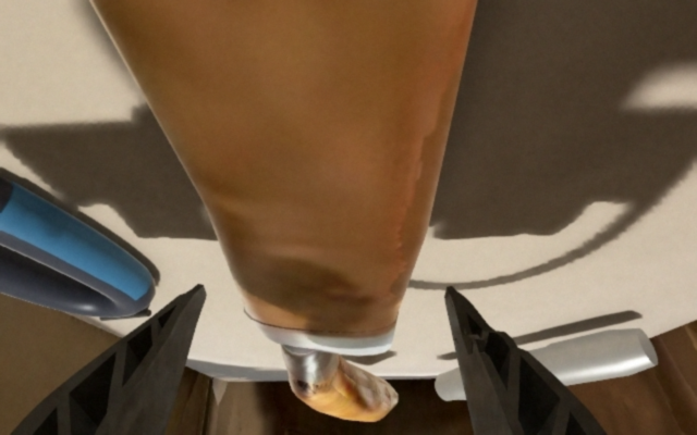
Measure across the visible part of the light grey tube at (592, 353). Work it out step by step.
Real size ≈ 2.0 cm
Edges: (588, 335), (598, 380)
Apparent size = sqrt((598 - 588)^2 + (380 - 335)^2) = 46 px
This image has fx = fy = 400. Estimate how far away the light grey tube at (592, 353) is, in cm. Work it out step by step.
Depth = focal length * real size / apparent size = 400 * 2.0 / 46 = 17.4 cm
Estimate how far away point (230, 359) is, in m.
0.261
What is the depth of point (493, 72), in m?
0.069
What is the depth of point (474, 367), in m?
0.089
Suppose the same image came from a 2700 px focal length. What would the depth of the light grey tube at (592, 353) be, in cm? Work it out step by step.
Depth = focal length * real size / apparent size = 2700 * 2.0 / 46 = 117.4 cm
